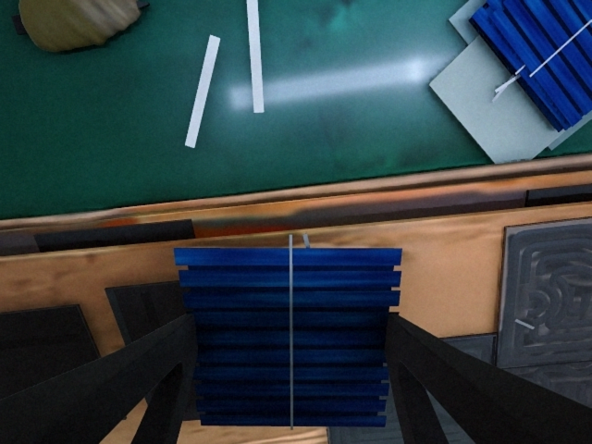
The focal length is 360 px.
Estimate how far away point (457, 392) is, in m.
0.07
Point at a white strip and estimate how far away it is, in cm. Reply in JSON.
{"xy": [252, 37], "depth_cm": 16.9}
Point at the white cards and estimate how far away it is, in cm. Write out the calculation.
Location: (503, 128)
Endpoints: (452, 61), (537, 155)
Size in the image = √((537 − 452)² + (155 − 61)²) = 127 px
Physical size ≈ 6.5 cm
Distance = focal length × physical size / size in the image = 360 × 6.5 / 127 = 18.4 cm
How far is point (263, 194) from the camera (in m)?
0.18
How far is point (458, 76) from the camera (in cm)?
17.1
